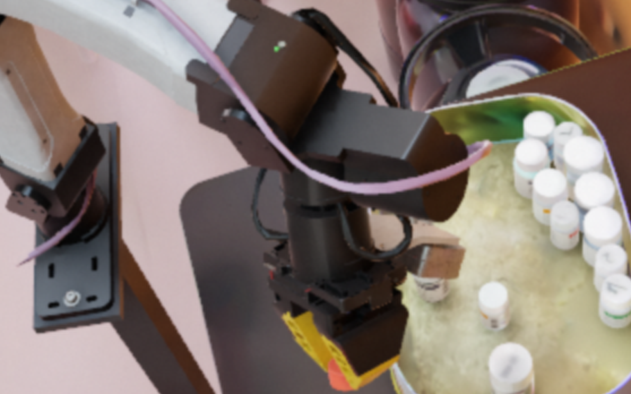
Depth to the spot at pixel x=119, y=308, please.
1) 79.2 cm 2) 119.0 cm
2
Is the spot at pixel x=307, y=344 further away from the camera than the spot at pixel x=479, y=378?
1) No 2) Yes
1
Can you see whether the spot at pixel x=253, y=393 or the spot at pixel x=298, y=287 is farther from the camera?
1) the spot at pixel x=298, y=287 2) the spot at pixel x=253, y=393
2
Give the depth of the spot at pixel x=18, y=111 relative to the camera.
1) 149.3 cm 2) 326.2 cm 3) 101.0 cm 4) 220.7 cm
3
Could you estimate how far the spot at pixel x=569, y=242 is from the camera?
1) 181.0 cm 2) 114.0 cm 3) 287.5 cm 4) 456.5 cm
2
